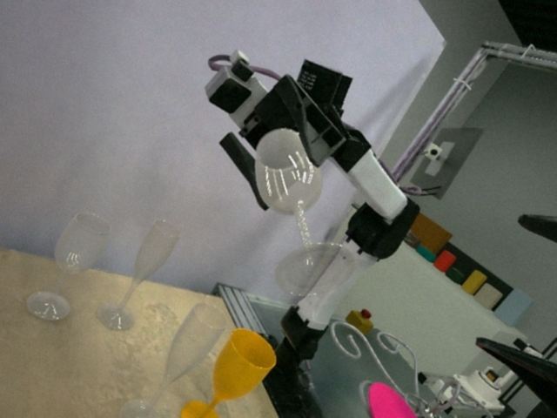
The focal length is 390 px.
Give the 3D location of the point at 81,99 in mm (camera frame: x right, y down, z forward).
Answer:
(-361, -200, 715)

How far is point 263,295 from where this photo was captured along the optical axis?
3.888ft

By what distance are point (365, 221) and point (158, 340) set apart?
46.4 centimetres

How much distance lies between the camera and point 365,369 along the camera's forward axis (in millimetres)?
1143

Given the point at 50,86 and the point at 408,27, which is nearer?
the point at 50,86

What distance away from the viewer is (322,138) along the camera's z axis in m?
0.453

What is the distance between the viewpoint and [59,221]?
0.803m

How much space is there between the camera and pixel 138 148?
0.809 m

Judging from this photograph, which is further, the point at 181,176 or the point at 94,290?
the point at 181,176

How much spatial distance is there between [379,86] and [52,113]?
0.796m

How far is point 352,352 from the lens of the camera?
1189mm

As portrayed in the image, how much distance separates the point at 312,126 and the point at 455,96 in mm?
759

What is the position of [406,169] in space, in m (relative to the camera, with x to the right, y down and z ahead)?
(0.363, -0.112, 1.105)

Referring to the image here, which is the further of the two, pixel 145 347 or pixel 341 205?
pixel 341 205

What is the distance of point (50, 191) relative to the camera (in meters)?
0.767

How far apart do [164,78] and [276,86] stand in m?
0.411

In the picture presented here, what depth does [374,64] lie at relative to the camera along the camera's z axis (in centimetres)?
103.2
